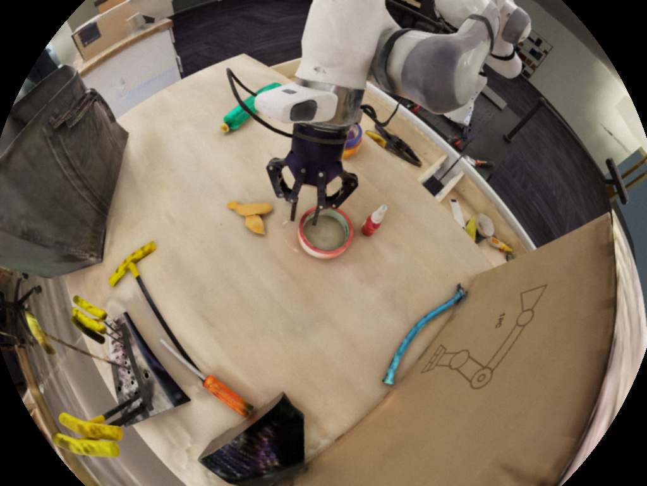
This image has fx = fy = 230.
The distance between the lens and the dark grey bag at <62, 212> is 223 mm.
Looking through the camera, the red tape roll at <323, 255> is about 386 mm away.
As far as I can tell, the orange screwdriver at <213, 383> is 288 mm from the camera.
